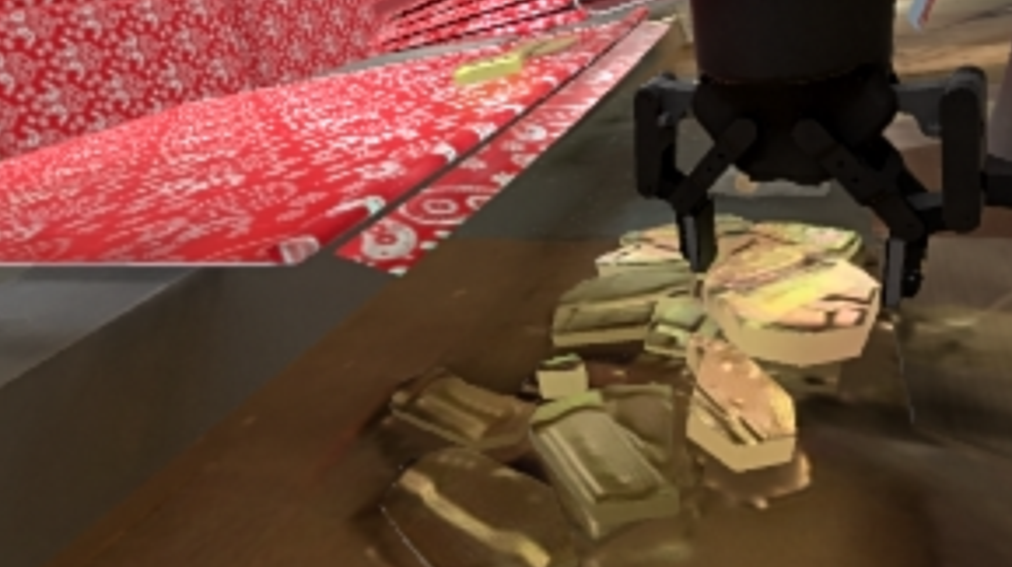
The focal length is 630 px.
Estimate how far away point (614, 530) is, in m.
0.21
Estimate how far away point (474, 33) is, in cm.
133.8
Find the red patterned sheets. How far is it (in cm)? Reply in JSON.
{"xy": [513, 19], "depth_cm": 125.7}
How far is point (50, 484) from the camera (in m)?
0.23
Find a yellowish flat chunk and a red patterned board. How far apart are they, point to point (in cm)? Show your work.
Yellowish flat chunk: at (789, 285), depth: about 30.7 cm
Red patterned board: at (316, 190), depth: about 33.6 cm
Difference across the image: about 24.5 cm
Depth difference = 33.6 - 30.7 = 2.9 cm
Straight-line distance = sqrt(difference across the image^2 + depth difference^2) = sqrt(24.5^2 + 2.9^2) = 24.7 cm
